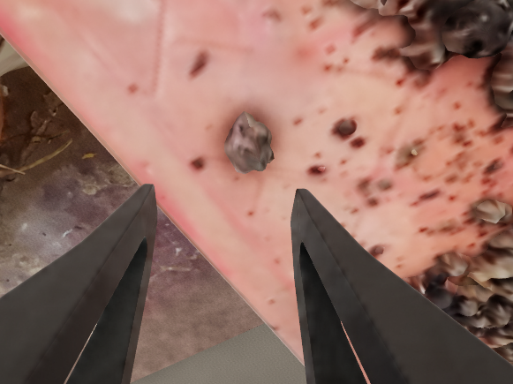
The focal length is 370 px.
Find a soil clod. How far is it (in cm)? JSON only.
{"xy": [248, 153], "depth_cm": 13.6}
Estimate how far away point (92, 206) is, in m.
1.059
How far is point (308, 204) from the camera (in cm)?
9.3
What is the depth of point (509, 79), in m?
0.128
